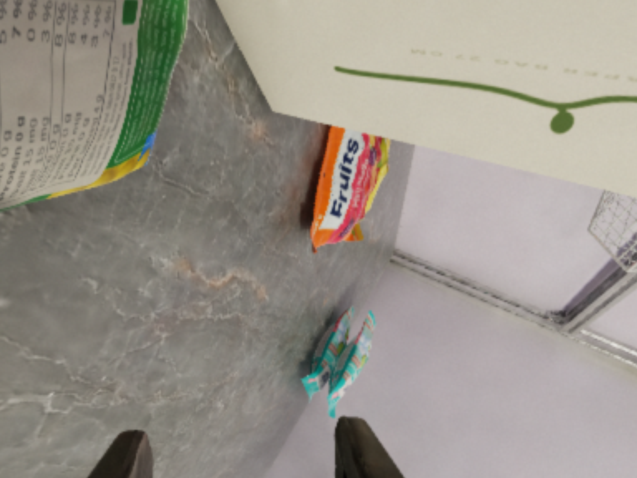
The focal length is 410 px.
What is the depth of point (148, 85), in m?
0.105
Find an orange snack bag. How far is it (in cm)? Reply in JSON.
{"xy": [350, 190], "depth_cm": 39.4}
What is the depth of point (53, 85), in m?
0.080
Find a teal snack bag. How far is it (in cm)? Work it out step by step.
Position in the image: (314, 380)
Edge pixels: (306, 393), (352, 305)
Size in pixels = sqrt((352 - 306)^2 + (393 - 305)^2) = 99 px
Actual size ≈ 15.7 cm
Depth = focal length * actual size / size in pixels = 410 * 15.7 / 99 = 65.0 cm
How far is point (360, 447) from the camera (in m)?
0.085
